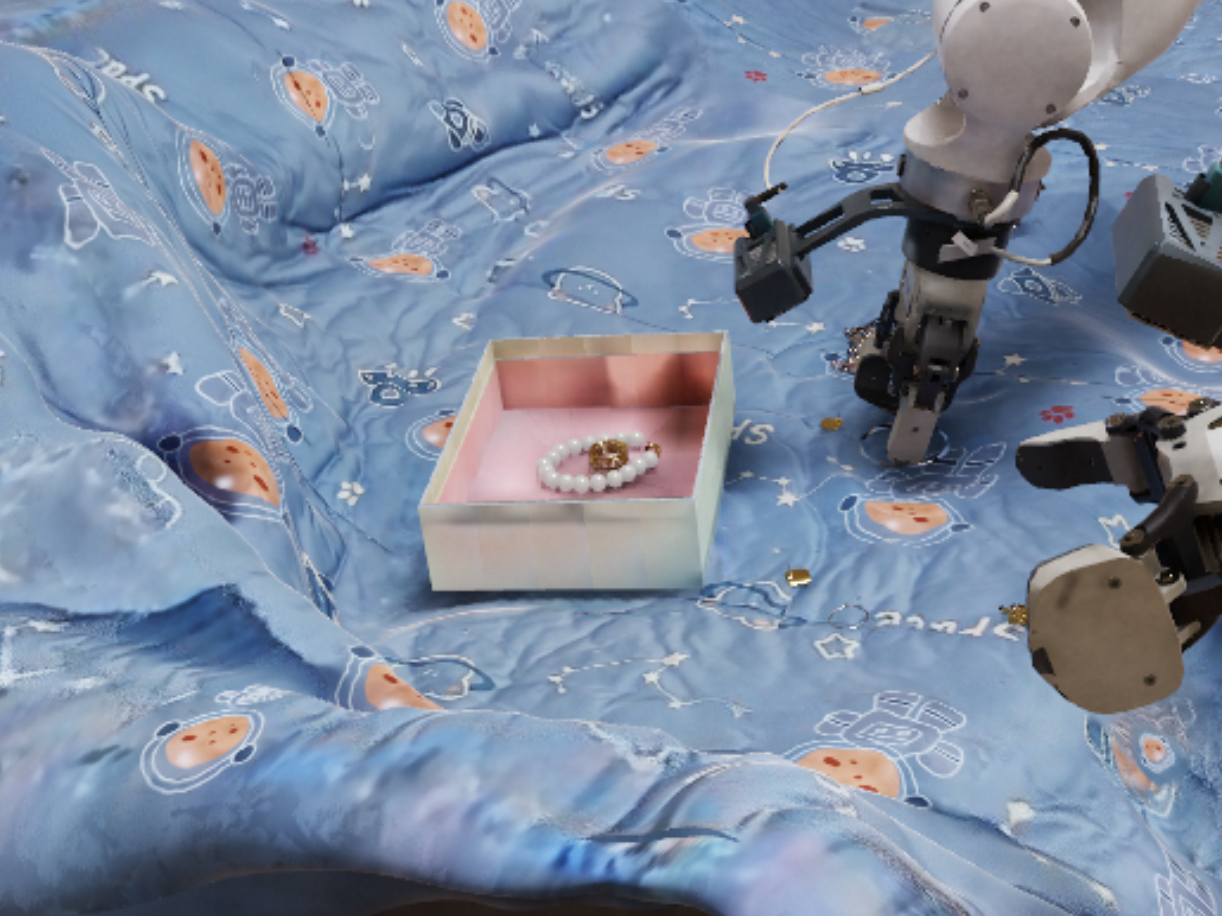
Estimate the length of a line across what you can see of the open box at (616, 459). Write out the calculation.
True size ≈ 16.9 cm
Opposite edges: (436, 462), (728, 458)
Size in the image = √((728 − 436)² + (462 − 458)²) = 292 px
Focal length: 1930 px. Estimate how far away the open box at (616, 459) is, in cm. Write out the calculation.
Depth = focal length × true size / size in the image = 1930 × 16.9 / 292 = 111.7 cm
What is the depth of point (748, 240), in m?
1.095
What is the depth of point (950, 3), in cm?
99.3
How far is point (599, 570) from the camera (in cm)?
103.7
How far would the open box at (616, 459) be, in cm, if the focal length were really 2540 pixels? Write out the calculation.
Depth = focal length × true size / size in the image = 2540 × 16.9 / 292 = 147.0 cm
